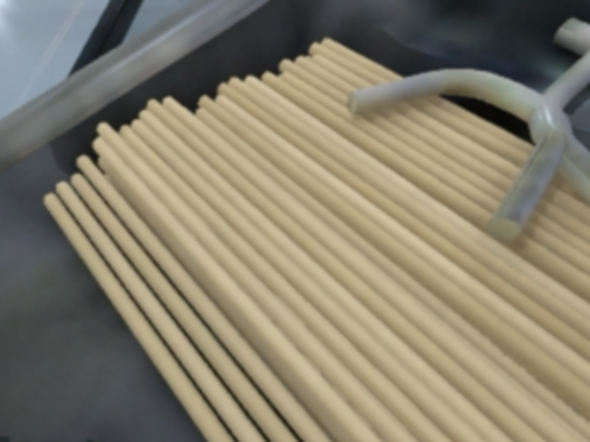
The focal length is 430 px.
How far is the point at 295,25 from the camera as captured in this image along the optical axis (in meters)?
0.133

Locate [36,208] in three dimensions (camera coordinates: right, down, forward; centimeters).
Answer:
(-5.3, -0.2, 7.8)

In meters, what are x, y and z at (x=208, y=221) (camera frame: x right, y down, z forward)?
(-0.016, 0.001, 0.073)

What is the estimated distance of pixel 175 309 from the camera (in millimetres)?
62

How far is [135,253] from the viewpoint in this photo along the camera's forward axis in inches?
2.70

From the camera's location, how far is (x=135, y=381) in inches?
2.19

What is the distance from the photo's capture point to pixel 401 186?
88mm

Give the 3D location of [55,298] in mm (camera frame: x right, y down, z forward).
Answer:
(-41, 13, 63)

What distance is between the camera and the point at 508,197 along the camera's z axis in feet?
0.265

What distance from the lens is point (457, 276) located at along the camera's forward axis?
75 millimetres

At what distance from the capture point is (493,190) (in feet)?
0.288

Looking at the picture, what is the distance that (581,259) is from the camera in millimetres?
79
